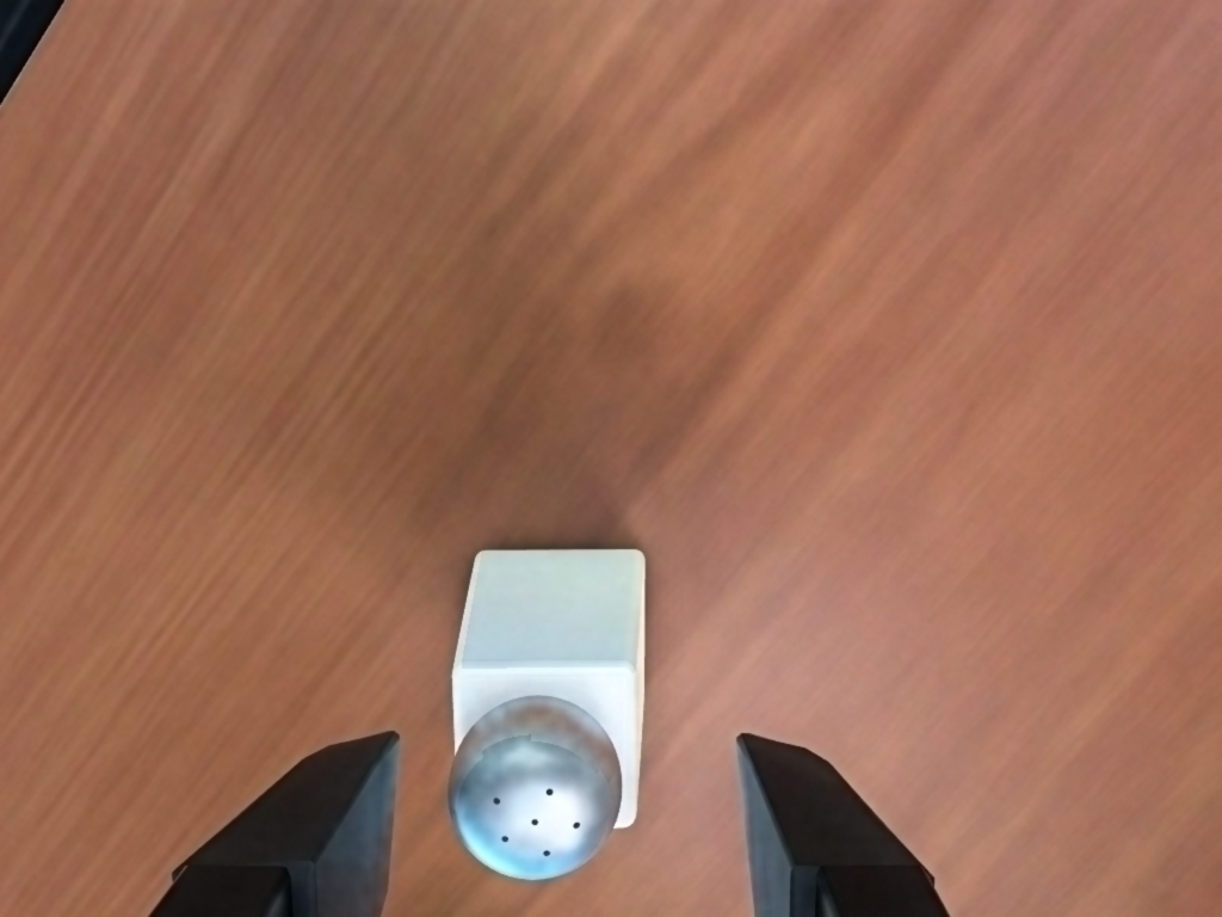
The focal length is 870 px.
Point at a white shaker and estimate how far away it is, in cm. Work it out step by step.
Position in the image: (585, 645)
Endpoints: (453, 709), (642, 717)
Size in the image = √((642 - 453)² + (717 - 709)²) = 189 px
Actual size ≈ 3.1 cm
Distance = focal length × actual size / size in the image = 870 × 3.1 / 189 = 14.3 cm
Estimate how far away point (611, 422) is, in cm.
18.4
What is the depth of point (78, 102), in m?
0.172
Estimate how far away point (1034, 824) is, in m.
0.203
